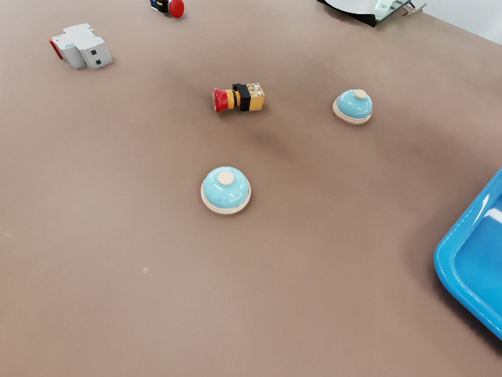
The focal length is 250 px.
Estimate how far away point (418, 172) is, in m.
0.383
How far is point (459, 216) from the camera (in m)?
0.348
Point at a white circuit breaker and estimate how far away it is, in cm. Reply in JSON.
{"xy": [91, 52], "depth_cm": 42.6}
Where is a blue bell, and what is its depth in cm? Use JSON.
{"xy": [227, 187], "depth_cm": 30.5}
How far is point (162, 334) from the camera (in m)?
0.251
